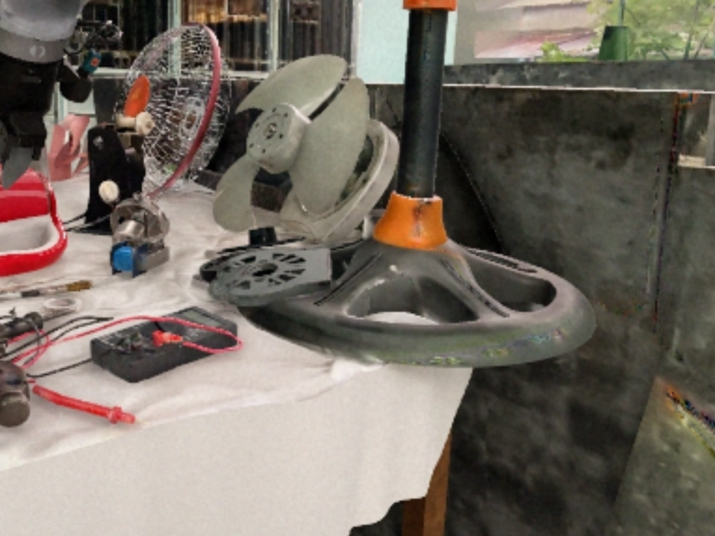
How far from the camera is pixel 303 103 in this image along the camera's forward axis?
1263mm

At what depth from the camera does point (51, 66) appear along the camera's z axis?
670mm

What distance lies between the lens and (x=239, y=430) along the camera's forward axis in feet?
2.05

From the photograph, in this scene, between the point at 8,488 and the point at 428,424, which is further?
the point at 428,424

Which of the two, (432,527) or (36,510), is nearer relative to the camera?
(36,510)

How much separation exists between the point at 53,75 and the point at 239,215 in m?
0.56

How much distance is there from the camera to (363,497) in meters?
0.76

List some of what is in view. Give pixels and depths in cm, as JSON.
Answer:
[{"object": "black handled hammer", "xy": [8, 402], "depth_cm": 53.7}, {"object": "motor", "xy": [152, 251], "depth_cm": 97.4}, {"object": "fan guard", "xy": [139, 88], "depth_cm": 146.3}, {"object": "fan stand", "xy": [441, 288], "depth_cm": 82.8}, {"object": "grey fan blade", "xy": [344, 122], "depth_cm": 115.5}]

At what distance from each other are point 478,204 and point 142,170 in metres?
0.55

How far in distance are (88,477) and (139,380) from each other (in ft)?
0.37

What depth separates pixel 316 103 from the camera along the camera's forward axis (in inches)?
49.45

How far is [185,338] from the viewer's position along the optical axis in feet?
2.26

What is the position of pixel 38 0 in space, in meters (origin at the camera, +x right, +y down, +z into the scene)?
(-0.303, -0.254, 0.662)

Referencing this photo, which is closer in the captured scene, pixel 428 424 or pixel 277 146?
pixel 428 424

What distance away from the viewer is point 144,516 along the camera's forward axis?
589mm

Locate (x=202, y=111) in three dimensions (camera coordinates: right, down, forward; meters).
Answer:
(-0.329, -0.334, 1.526)

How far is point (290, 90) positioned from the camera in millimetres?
1288

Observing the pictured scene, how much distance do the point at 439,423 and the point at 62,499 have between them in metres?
0.42
